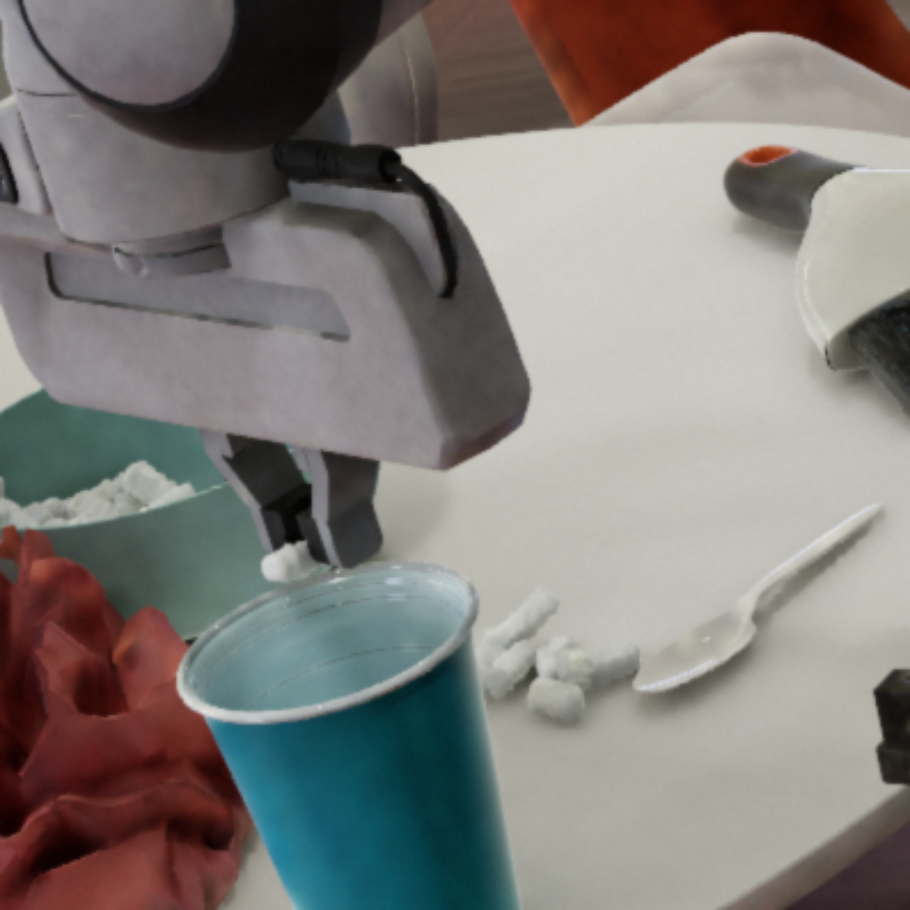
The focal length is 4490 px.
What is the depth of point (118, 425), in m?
1.759
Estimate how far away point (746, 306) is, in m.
1.824
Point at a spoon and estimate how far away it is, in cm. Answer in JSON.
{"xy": [688, 661], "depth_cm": 153.0}
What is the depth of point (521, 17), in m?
3.124
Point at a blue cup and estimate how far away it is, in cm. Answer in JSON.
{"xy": [365, 833], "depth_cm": 132.0}
